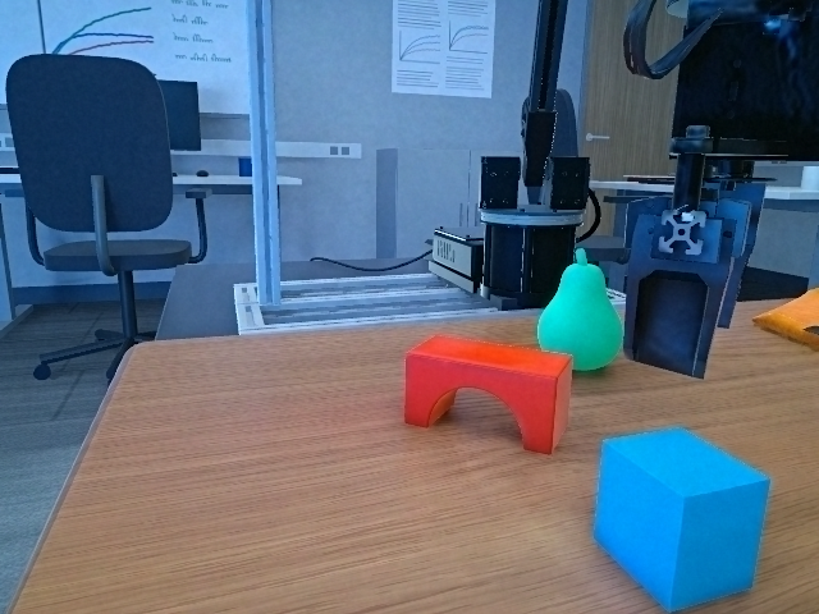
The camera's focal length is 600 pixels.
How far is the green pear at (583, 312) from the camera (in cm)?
29.2
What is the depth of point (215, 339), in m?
0.34
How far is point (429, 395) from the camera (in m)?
0.23
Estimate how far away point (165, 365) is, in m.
0.30
